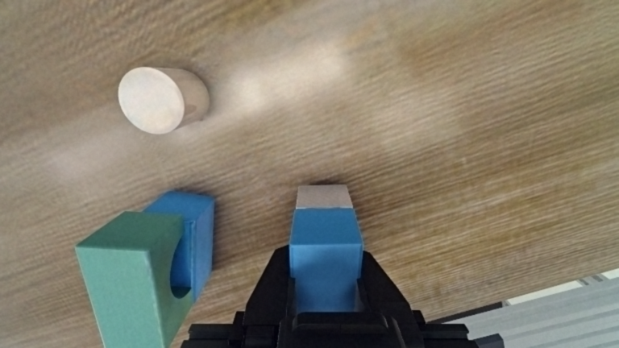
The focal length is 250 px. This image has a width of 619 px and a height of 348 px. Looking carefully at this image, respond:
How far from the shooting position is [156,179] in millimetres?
157

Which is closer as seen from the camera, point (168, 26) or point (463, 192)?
point (168, 26)

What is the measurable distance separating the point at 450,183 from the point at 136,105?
174 millimetres

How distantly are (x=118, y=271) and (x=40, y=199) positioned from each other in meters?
0.110

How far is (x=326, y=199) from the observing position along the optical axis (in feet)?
0.454

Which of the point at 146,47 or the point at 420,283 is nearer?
the point at 146,47

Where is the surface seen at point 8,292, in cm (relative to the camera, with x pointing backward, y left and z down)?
(-19.0, 22.4, 8.8)

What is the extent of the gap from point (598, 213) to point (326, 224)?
0.615 feet

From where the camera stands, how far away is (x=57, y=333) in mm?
205

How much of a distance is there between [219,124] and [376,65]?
0.092 meters

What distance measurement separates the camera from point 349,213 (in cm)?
12.0

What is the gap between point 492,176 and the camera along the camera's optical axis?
15.6 centimetres

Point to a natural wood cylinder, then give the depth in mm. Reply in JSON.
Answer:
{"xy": [183, 98], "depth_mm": 111}

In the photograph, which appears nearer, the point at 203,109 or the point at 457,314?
the point at 203,109

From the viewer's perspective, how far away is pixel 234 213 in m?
0.166

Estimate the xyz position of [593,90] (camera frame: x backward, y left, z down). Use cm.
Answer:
(-13.8, -15.5, -4.5)

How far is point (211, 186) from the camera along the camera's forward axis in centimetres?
15.9

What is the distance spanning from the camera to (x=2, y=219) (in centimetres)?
16.8

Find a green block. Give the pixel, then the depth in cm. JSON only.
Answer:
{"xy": [122, 265], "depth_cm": 10.6}
